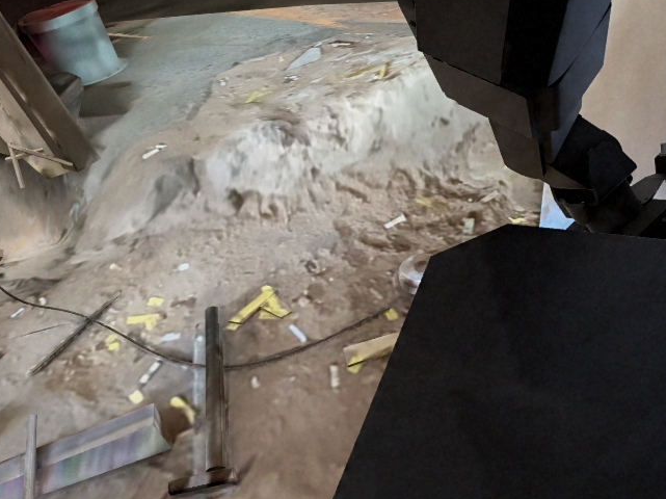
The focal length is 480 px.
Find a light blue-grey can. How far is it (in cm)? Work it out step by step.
Location: (68, 29)
Edges: (42, 55), (105, 30)
Apparent span = √((105 − 42)² + (55 − 30)²) = 68 px
Physical span ≈ 17.2 cm
Depth = focal length × physical span ÷ apparent span = 480 × 17.2 ÷ 68 = 121.4 cm
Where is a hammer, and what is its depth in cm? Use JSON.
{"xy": [214, 425], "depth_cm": 62.5}
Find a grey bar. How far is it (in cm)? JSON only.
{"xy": [134, 435], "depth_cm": 60.0}
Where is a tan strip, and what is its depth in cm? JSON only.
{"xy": [354, 357], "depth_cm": 68.8}
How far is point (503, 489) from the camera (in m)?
0.307
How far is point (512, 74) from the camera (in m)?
0.285
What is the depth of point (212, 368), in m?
0.686
